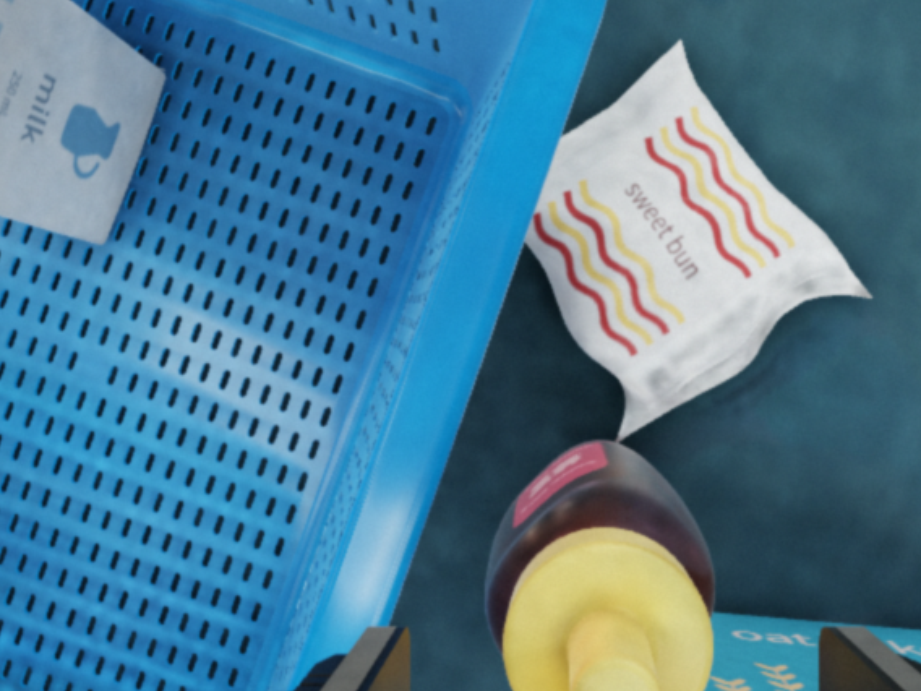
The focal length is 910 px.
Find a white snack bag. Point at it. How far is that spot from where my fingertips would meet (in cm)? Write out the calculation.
Where the fingertips would meet: pixel (613, 680), depth ≈ 16.2 cm
White snack bag: pixel (633, 200), depth ≈ 29.1 cm
Forward = object depth − fingertip depth = 29.1 − 16.2 = 12.9 cm
Right of the fingertips ≈ 1.4 cm
Down from the fingertips ≈ -10.8 cm
Total distance = √(forward² + right² + down²) = √(12.9² + 1.4² + (-10.8)²) = 16.9 cm
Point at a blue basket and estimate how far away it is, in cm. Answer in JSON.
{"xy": [339, 552], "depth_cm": 21.7}
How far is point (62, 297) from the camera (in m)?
0.32
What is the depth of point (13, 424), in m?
0.32
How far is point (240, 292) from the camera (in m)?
0.32
